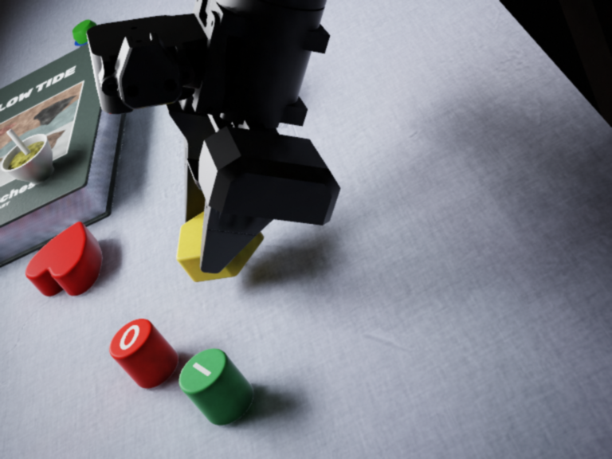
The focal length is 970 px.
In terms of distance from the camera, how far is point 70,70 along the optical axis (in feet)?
2.84

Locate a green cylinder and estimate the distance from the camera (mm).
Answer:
(225, 391), 484 mm

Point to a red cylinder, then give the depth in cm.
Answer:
[137, 343], 53.1 cm

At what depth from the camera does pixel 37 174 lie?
0.72 m

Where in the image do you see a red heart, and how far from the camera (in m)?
[49,266], 0.656 m

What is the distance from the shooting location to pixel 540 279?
46.6 cm

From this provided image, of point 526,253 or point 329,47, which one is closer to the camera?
point 526,253

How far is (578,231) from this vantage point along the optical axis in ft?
1.57

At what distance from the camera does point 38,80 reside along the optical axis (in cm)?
88.6

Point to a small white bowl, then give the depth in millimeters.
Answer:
(39, 156), 710 millimeters

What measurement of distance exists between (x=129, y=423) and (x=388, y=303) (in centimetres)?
15.8

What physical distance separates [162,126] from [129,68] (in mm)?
325

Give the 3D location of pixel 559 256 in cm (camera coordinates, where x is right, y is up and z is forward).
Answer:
(12.3, -1.3, 47.1)

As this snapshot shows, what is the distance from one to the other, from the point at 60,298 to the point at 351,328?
0.25 metres

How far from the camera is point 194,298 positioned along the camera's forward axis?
0.59 meters

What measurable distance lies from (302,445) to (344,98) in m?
0.29

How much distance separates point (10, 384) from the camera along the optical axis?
0.61 m

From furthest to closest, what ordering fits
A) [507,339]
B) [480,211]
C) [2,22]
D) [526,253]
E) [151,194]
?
[2,22] → [151,194] → [480,211] → [526,253] → [507,339]

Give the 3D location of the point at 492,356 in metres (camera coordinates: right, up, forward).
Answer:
(0.086, -0.058, 0.446)

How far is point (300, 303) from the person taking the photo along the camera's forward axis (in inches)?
21.19

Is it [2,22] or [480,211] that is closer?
[480,211]
